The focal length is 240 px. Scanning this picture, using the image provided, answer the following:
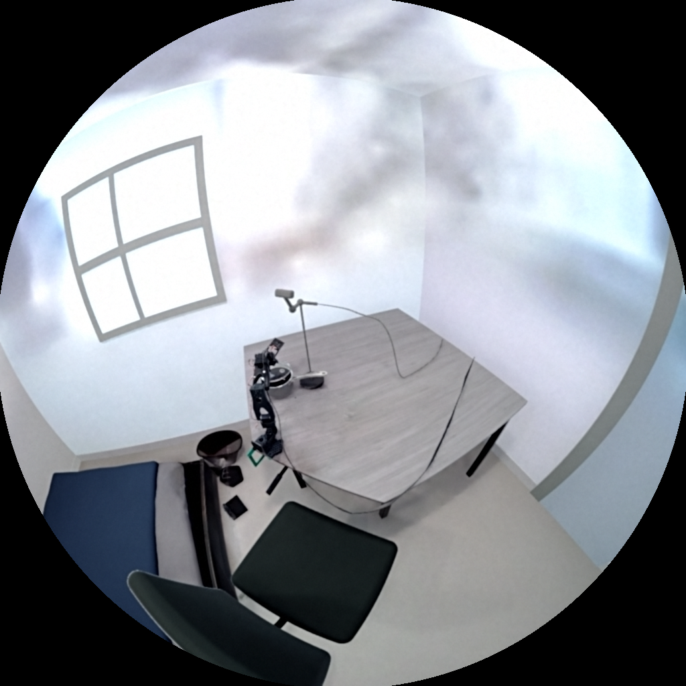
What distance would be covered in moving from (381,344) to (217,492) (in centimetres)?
147.5

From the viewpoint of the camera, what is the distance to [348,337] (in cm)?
146.8

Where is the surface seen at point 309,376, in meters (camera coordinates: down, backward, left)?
(0.143, -1.014, 0.143)

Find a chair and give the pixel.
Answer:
[299, 583]

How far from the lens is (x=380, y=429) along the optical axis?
86.9 cm

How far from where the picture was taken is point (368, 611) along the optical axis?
427mm

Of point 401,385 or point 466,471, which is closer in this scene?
point 401,385

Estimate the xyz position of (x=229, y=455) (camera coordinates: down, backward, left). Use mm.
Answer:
(789, -1410, 794)

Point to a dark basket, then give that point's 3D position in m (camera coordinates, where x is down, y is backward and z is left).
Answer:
[213,445], at (0.751, -1.466, 0.953)

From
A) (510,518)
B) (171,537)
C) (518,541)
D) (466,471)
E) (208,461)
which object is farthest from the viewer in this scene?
(208,461)

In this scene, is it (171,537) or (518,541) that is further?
(518,541)

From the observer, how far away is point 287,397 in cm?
104.5

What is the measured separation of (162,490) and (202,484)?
26.4cm

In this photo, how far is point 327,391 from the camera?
1070mm

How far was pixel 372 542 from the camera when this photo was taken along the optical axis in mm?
655

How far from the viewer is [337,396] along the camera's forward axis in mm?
1041

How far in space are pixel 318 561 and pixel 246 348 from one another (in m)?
1.223

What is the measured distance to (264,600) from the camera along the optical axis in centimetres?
44.2

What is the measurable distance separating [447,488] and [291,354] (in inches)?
51.79
